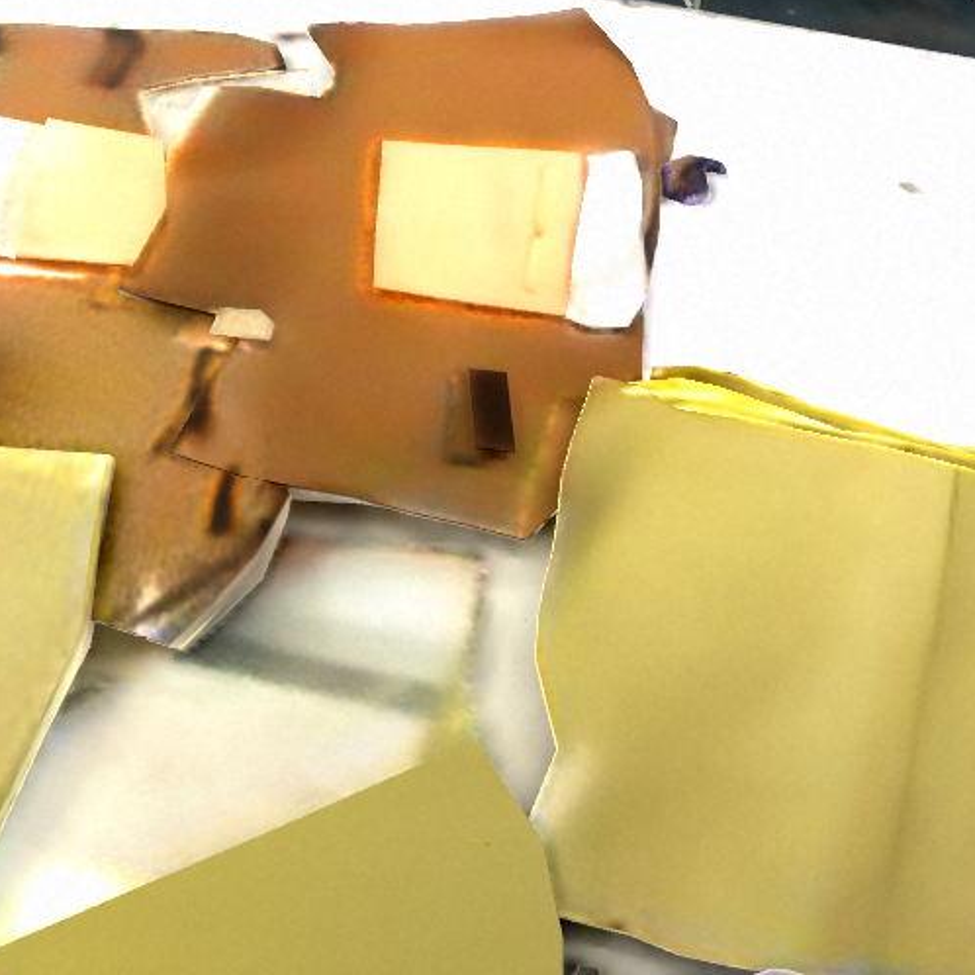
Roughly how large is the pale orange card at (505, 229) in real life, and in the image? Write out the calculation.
Physical size ≈ 20.2 cm
Endpoints: (375, 220), (577, 235)
Apparent size = √((577 − 375)² + (235 − 220)²) = 203 px
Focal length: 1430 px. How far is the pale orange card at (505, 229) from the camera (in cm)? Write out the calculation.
Depth = focal length × physical size ÷ apparent size = 1430 × 20.2 ÷ 203 = 142.3 cm
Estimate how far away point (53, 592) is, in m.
1.220
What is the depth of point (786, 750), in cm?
119.8
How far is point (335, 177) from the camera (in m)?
1.452
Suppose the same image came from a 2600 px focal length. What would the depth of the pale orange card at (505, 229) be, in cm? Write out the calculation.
Depth = focal length × physical size ÷ apparent size = 2600 × 20.2 ÷ 203 = 258.7 cm
